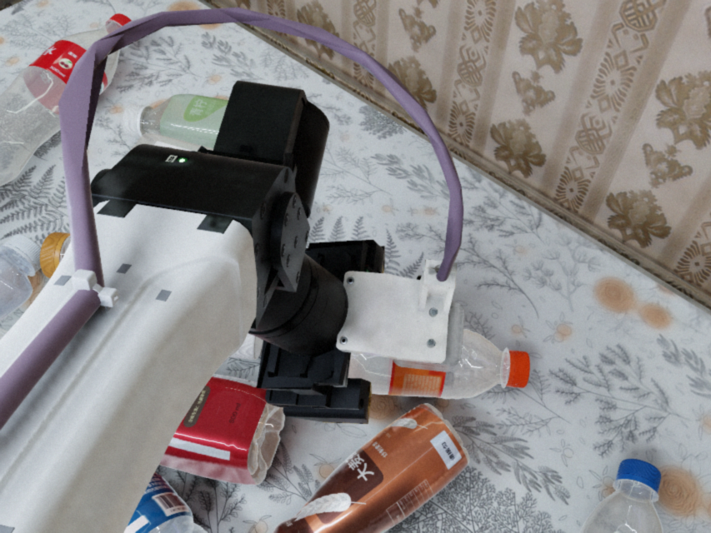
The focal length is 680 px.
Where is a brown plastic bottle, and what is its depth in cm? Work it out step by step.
Position in the image: (418, 474)
Edges: (346, 458), (398, 523)
Apparent size = √((398 − 346)² + (523 − 458)²) = 83 px
True size ≈ 5.6 cm
Depth = focal length × true size / apparent size = 680 × 5.6 / 83 = 45.9 cm
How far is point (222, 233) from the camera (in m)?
0.247
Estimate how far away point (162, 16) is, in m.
0.306
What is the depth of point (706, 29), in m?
0.500
